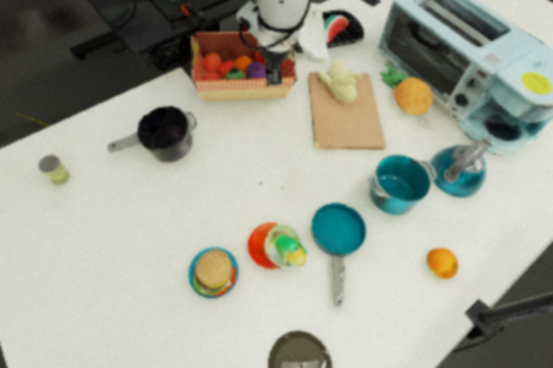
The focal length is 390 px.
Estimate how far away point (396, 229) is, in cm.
85.0
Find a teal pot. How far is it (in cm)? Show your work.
Pixel: (388, 179)
Edge pixels: (375, 205), (420, 160)
Span in pixels = √((420 - 375)² + (205 - 160)²) = 64 px
Real span ≈ 13.9 cm
Distance = focal length · real span / span in pixels = 390 · 13.9 / 64 = 84.7 cm
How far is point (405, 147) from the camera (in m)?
0.981
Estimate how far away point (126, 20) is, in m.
1.084
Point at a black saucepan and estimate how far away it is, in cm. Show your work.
Pixel: (153, 132)
Edge pixels: (148, 152), (157, 107)
Span in pixels = √((157 - 148)² + (152 - 107)²) = 46 px
Real span ≈ 11.1 cm
Distance = focal length · real span / span in pixels = 390 · 11.1 / 46 = 94.1 cm
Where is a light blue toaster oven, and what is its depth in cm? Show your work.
Pixel: (462, 53)
Edge pixels: (389, 13), (552, 121)
Span in pixels = √((552 - 389)² + (121 - 13)²) = 196 px
Real span ≈ 46.1 cm
Distance = focal length · real span / span in pixels = 390 · 46.1 / 196 = 91.7 cm
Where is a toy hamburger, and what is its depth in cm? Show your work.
Pixel: (217, 270)
Edge pixels: (197, 290), (230, 257)
Span in pixels = √((230 - 197)² + (290 - 257)²) = 47 px
Real span ≈ 8.9 cm
Distance = focal length · real span / span in pixels = 390 · 8.9 / 47 = 73.9 cm
